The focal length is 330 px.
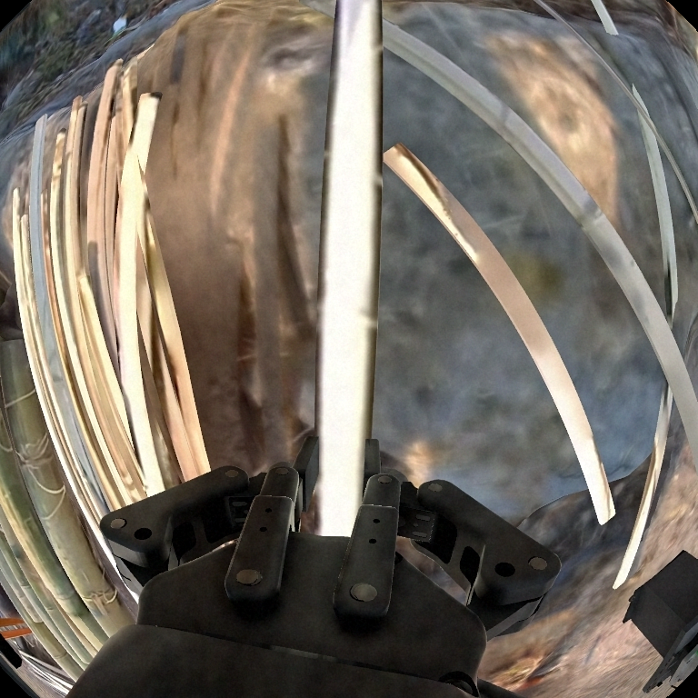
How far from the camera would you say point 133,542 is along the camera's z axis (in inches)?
2.52

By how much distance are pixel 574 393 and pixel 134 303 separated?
41.2cm

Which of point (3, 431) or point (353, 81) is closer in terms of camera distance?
point (353, 81)

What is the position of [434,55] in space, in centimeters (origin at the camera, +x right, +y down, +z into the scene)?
(7.8, -26.7, 20.3)

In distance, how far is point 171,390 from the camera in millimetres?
284

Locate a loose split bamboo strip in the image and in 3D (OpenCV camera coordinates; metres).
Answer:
(96, 258), at (-0.267, -0.096, 0.262)

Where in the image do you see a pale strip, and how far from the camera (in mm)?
(653, 159), 202 mm

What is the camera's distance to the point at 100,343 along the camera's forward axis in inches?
10.61

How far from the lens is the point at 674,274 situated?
8.59 inches

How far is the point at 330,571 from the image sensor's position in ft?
0.227

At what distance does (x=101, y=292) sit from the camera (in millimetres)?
267

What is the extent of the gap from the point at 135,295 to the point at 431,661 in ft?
1.089

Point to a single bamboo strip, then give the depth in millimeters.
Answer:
[620, 260], 216 millimeters

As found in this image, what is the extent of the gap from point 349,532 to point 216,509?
0.083 meters

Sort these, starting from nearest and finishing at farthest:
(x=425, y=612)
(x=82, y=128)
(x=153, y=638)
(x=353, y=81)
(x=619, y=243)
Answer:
(x=153, y=638)
(x=425, y=612)
(x=353, y=81)
(x=619, y=243)
(x=82, y=128)

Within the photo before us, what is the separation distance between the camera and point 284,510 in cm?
8.6

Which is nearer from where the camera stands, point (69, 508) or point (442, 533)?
point (442, 533)

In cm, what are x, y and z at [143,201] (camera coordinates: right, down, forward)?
(-18.9, -13.6, 23.6)

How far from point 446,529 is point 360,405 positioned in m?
0.069

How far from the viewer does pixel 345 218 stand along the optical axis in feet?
0.460
